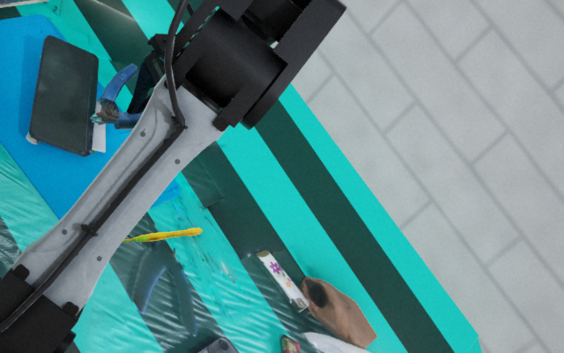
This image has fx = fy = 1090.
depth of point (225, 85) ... 0.83 m
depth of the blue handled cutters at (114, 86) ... 1.22 m
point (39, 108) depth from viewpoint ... 1.19 m
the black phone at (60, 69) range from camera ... 1.25 m
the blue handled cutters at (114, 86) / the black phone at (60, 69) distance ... 0.08 m
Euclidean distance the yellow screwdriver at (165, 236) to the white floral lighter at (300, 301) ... 0.19 m
